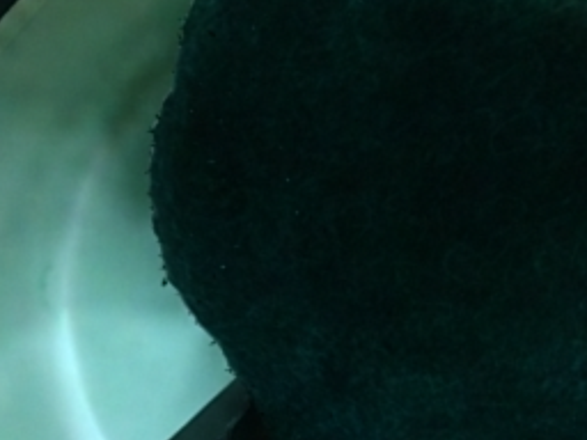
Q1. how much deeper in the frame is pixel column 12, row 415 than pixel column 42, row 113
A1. 3.1 centimeters

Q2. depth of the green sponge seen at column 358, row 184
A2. 6.3 centimeters

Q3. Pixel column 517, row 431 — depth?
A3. 7.7 centimeters

